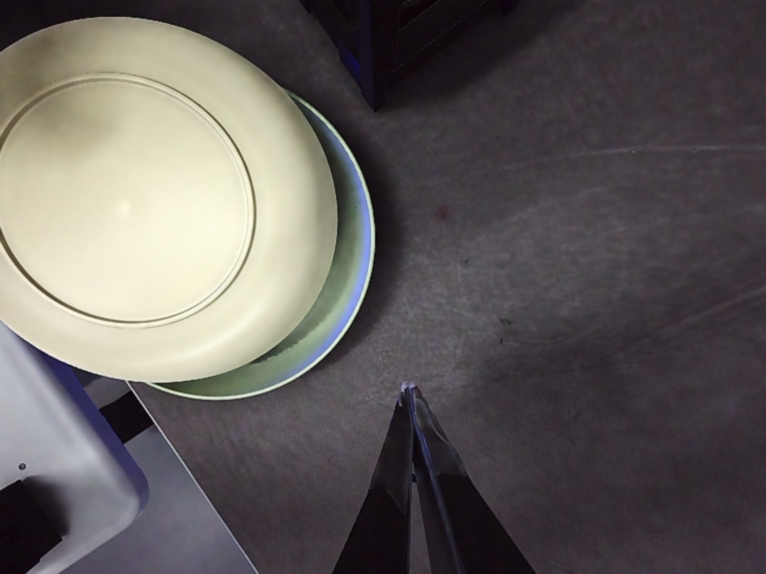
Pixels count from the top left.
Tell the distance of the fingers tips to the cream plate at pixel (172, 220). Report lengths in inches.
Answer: About 5.4 in straight-line.
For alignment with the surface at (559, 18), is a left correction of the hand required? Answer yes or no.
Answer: No.
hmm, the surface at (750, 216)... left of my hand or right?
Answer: Should be right.
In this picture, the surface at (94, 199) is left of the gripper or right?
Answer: Left, that's it.
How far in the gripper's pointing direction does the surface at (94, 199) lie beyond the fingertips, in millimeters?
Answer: 65 mm forward.
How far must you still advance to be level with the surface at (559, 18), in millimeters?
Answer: About 181 mm, forward only.
